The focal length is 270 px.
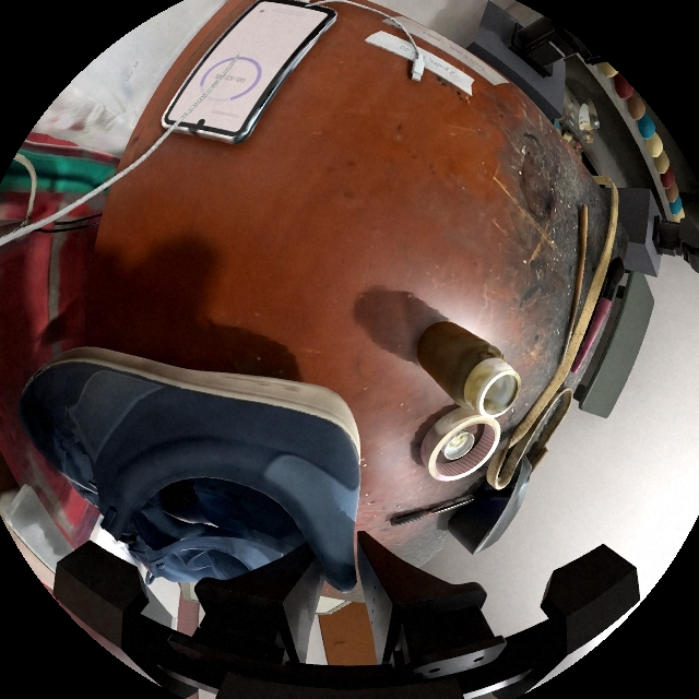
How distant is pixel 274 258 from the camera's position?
0.179 m

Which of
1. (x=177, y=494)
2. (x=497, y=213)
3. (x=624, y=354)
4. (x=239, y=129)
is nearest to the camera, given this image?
(x=177, y=494)

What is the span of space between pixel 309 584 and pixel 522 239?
0.296 m

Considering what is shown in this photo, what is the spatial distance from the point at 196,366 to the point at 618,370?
76.51 inches

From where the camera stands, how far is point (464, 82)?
138mm

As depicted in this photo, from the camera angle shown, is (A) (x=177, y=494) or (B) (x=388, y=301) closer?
(A) (x=177, y=494)

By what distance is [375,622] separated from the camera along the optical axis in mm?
60

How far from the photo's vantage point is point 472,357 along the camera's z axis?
157 millimetres

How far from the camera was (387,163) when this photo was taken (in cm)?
16.5

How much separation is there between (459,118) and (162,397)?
0.302 m

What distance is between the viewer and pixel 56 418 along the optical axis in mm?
95

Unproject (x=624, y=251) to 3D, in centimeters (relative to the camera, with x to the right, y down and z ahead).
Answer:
(43.2, -15.4, 23.7)

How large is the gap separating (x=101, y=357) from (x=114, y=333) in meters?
0.056

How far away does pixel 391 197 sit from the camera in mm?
176

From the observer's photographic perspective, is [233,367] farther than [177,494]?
Yes

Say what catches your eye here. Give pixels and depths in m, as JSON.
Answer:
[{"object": "black marker pen", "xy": [430, 511], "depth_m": 0.312}, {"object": "white tape roll", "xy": [448, 421], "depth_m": 0.250}, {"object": "blue sneaker", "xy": [247, 458], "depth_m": 0.100}, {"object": "long beige cord", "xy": [523, 428], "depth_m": 0.286}]

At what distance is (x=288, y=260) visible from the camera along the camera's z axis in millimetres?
182

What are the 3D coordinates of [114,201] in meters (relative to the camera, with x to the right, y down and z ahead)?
(-0.191, -0.120, 0.131)
